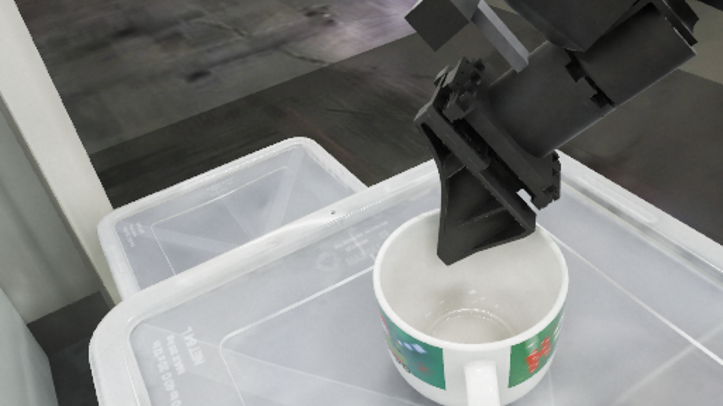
[request] Which of these two is further from the camera: the white cup located at (493, 315), the surface at (486, 57)?
[reply] the surface at (486, 57)
[request] Depth ordering question: the surface at (605, 31) in front of the surface at (131, 165) relative to the camera? Return a boolean.
[reply] true
[request] Given 200 cm, is the surface at (305, 174) nearer the camera than that? Return a boolean.
[reply] true
[request] How far is the surface at (275, 260) from where the picture was taken? In cm, please. A rough figure will do.
[reply] 53 cm
[request] What's the distance to the surface at (140, 320) from the camera position? In cm, please. A rough figure will do.
[reply] 50 cm
[request] Estimate depth: the surface at (492, 102). In cm, please. A rough figure will do.
[reply] 36 cm
[request] What is the distance between the surface at (492, 102) and the white cup located at (493, 315), measured point to point? In cm, please. A rough figure will do.
[reply] 17 cm
